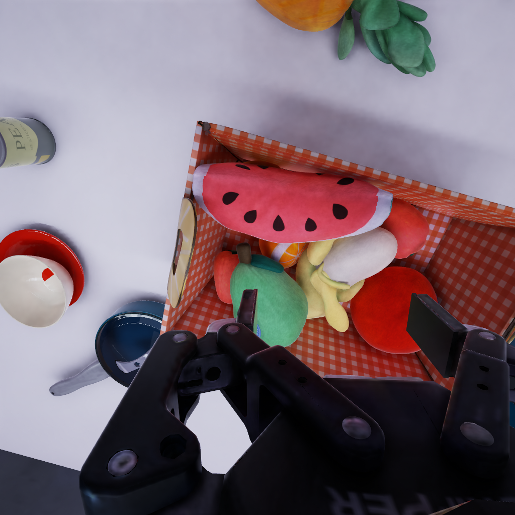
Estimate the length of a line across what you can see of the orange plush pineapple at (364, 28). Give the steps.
True span ≈ 12.1 cm
Edges: (262, 6), (430, 43)
Apparent span = √((430 − 262)² + (43 − 6)²) = 172 px
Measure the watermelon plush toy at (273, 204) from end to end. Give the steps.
True span ≈ 12.8 cm
Edges: (193, 194), (385, 219)
Apparent span = √((385 − 193)² + (219 − 194)²) = 194 px
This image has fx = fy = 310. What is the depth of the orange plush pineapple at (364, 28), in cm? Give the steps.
Depth = focal length × true span / apparent span = 310 × 12.1 / 172 = 21.8 cm
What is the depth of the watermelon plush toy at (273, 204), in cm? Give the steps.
Depth = focal length × true span / apparent span = 310 × 12.8 / 194 = 20.5 cm
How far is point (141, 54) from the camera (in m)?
0.273
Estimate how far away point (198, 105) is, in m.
0.286
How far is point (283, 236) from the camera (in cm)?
22.6
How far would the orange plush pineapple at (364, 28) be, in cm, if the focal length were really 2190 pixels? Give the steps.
Depth = focal length × true span / apparent span = 2190 × 12.1 / 172 = 154.1 cm
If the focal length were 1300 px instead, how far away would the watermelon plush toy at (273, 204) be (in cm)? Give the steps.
Depth = focal length × true span / apparent span = 1300 × 12.8 / 194 = 85.8 cm
